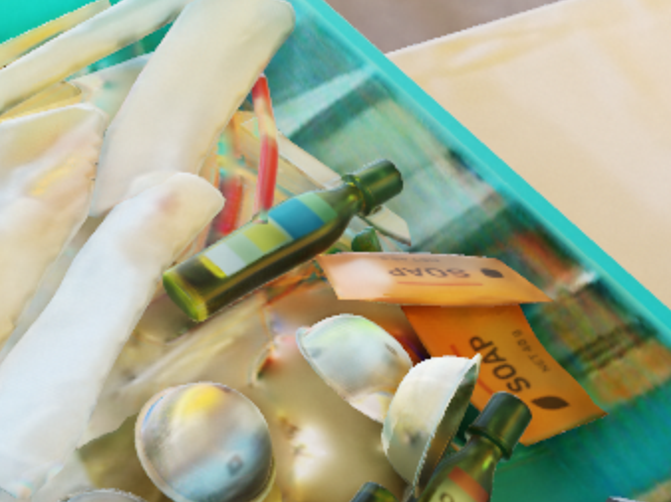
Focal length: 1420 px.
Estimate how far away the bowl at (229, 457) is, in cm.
53.9
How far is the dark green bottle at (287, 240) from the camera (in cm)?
59.9
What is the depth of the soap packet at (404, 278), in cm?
61.7
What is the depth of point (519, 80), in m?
0.777
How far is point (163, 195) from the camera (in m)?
0.618
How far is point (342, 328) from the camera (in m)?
0.565
